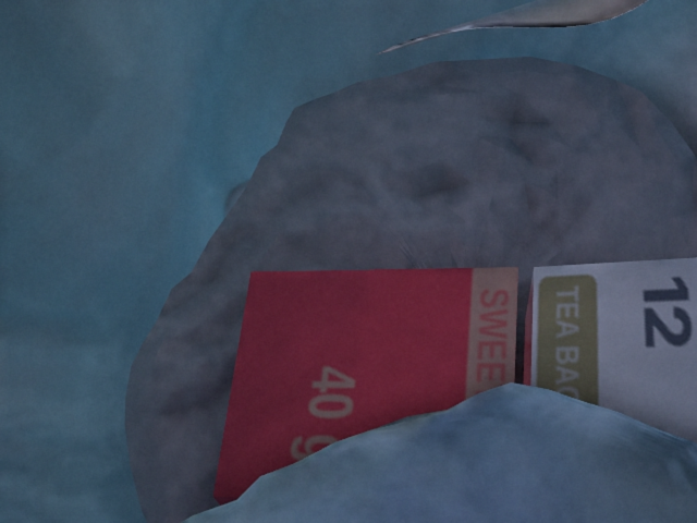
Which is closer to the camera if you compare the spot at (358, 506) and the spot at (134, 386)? The nearer to the camera, of the spot at (358, 506) and the spot at (134, 386), is the spot at (358, 506).
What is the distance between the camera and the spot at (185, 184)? The image puts the spot at (185, 184) at a depth of 11.0 inches.
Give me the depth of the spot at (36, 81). The distance from the camera to the spot at (36, 81) is 6.7 inches.
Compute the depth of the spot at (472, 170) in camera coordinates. In camera coordinates, the spot at (472, 170) has a depth of 9.1 inches.
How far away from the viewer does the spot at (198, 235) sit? The distance between the lens and the spot at (198, 235) is 12.0 inches.
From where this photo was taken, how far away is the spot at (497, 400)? From the viewpoint of this photo, the spot at (497, 400) is 5.5 inches away.
